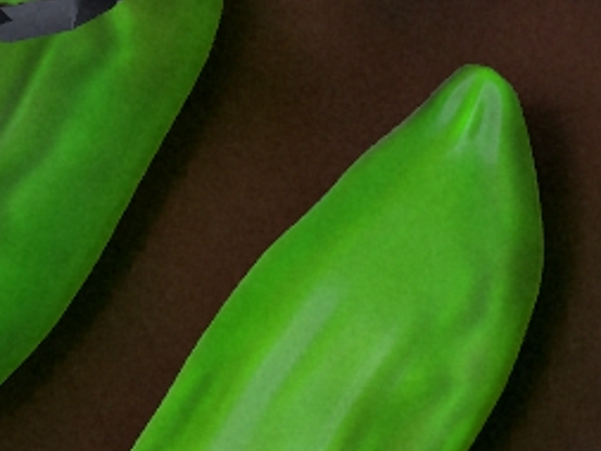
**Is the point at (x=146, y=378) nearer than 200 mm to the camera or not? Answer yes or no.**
no

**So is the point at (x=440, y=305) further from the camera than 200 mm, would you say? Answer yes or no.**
yes

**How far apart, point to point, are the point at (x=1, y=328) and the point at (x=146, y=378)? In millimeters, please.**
32 mm

